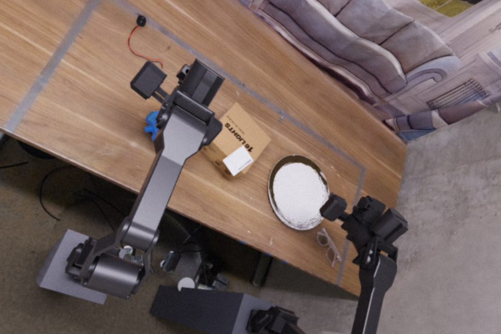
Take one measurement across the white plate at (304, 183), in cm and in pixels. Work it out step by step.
Physical size: about 26.1 cm
Edge pixels: (298, 154), (298, 229)
Apparent size = 229 - 154 = 75 px
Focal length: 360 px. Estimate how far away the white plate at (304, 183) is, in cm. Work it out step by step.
Depth = focal length * physical size / apparent size = 360 * 26.1 / 75 = 125.3 cm
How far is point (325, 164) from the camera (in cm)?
133.8
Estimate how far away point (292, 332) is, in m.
0.91
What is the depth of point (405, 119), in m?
1.48
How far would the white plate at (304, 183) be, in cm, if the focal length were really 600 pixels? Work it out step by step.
Depth = focal length * physical size / apparent size = 600 * 26.1 / 75 = 208.8 cm
